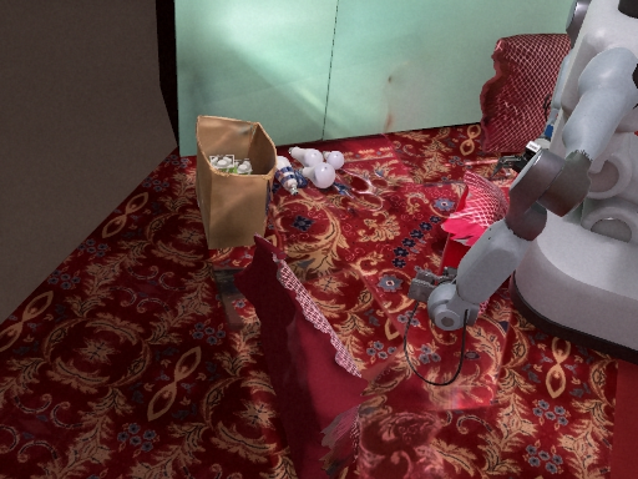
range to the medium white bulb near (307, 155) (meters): 2.33
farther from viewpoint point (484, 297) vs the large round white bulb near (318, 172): large round white bulb near (318, 172)
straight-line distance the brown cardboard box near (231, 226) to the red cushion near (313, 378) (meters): 0.77
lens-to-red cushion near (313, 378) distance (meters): 1.34
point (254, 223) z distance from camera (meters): 2.02
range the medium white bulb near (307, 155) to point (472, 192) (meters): 0.69
